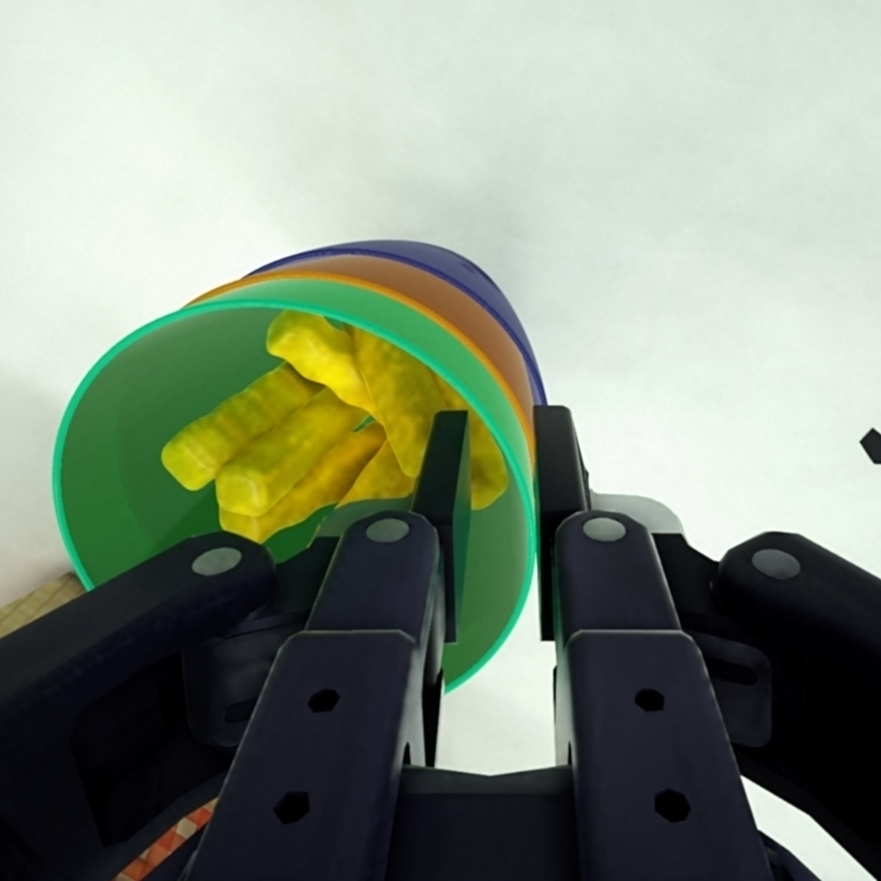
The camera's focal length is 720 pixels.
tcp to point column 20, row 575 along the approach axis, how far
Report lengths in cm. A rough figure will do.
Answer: It's 9 cm.
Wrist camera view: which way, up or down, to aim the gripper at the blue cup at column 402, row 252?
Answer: That's a move up.
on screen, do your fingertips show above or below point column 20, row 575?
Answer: The fingertips appear above point column 20, row 575 in the photo.
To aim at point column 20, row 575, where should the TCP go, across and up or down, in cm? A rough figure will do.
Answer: Go 17 cm to the left and 9 cm down.
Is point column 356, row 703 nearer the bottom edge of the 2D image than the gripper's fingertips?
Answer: Yes.
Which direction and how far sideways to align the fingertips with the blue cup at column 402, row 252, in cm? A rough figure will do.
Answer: From here, 2 cm to the left.
